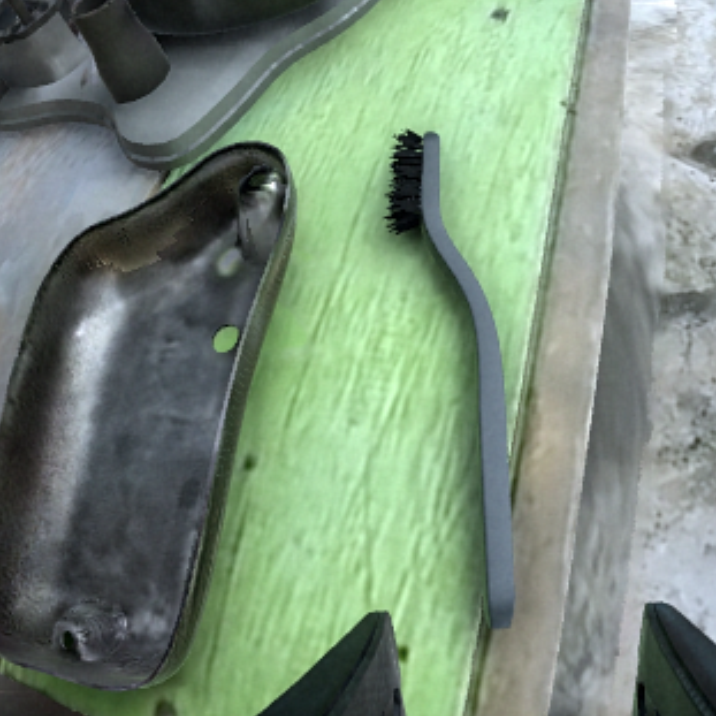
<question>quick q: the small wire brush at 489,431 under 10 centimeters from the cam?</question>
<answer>no</answer>
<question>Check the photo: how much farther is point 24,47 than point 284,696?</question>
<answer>Roughly 22.2 centimeters.</answer>
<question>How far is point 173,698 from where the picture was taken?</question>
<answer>About 18.2 centimeters.</answer>
